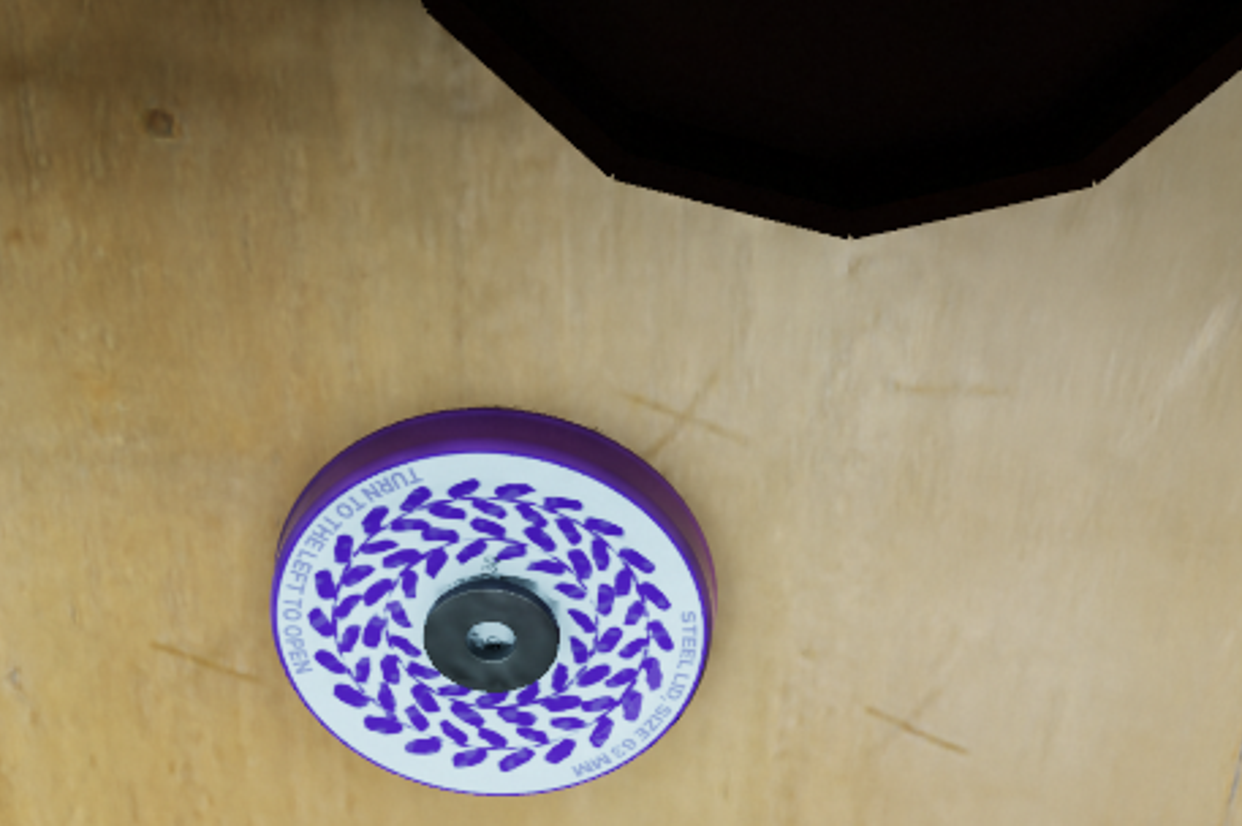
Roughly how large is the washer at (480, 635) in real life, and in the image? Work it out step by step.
Real size ≈ 2.0 cm
Edges: (423, 635), (559, 635)
Size in the image = 559 - 423 = 136 px
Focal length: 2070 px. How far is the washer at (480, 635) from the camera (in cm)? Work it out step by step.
Depth = focal length * real size / size in the image = 2070 * 2.0 / 136 = 30.4 cm
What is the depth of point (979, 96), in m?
0.14
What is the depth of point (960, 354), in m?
0.29
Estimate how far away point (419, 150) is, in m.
0.28
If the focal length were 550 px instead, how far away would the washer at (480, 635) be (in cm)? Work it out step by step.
Depth = focal length * real size / size in the image = 550 * 2.0 / 136 = 8.1 cm
